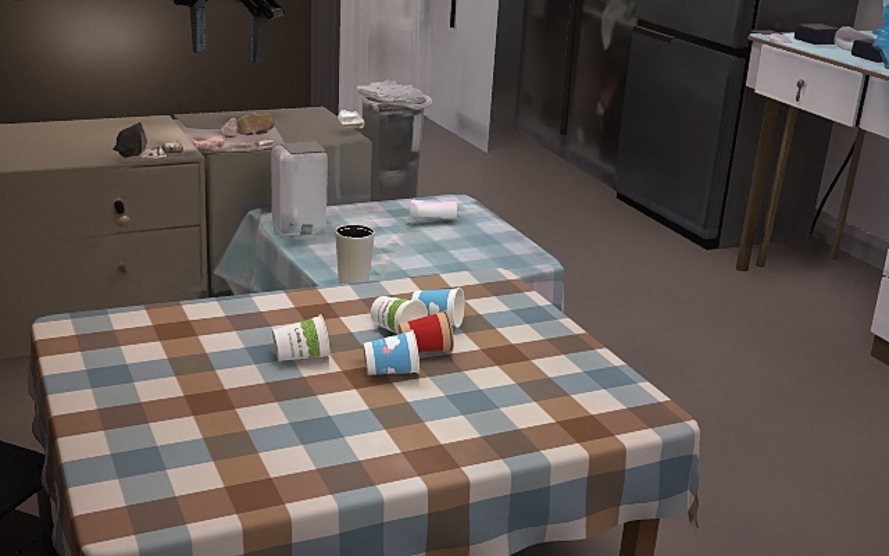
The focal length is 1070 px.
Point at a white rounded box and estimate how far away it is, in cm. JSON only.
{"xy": [304, 184], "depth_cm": 245.5}
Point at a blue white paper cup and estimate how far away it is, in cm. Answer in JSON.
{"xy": [391, 357], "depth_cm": 169.4}
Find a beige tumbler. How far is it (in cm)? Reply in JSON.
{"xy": [350, 267], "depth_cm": 218.3}
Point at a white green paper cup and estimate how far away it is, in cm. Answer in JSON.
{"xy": [311, 345], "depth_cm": 172.8}
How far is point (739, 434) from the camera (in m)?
2.481
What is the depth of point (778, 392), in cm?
268.1
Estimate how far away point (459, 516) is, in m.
1.472
